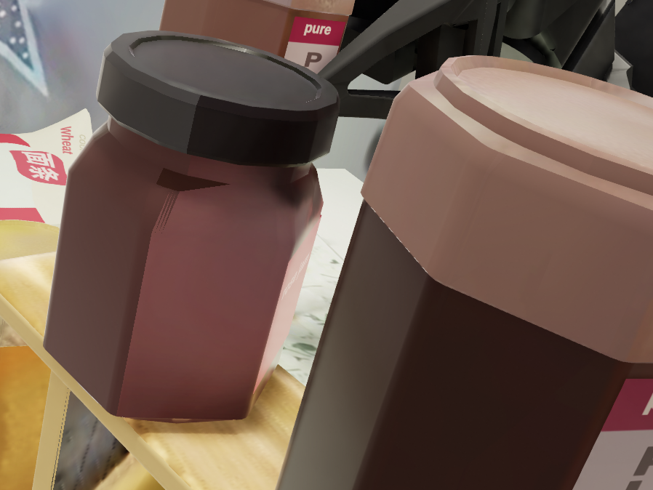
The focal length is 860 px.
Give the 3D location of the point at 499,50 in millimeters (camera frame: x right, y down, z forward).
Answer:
(76, -85, 374)

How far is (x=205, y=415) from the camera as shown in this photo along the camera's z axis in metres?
0.213

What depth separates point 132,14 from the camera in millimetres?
713

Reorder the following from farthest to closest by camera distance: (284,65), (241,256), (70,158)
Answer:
(70,158)
(284,65)
(241,256)

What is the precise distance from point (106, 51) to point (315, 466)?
0.336ft

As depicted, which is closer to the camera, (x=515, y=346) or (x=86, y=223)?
(x=515, y=346)

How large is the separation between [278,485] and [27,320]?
0.106m

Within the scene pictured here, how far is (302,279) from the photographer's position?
233mm

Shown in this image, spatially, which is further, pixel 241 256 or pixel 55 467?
pixel 55 467

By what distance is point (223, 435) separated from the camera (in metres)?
0.217

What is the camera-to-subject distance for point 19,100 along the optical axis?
0.692 meters

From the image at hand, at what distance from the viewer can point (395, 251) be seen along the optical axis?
13.4cm

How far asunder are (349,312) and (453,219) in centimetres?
3.4

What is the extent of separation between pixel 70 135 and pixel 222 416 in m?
0.524

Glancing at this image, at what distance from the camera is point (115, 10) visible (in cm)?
70.3

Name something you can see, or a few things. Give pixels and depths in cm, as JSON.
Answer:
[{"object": "small jar", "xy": [201, 336], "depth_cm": 20.1}]

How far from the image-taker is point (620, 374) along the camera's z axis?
0.381 ft

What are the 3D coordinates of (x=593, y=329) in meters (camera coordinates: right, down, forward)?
(0.036, 0.011, 0.115)
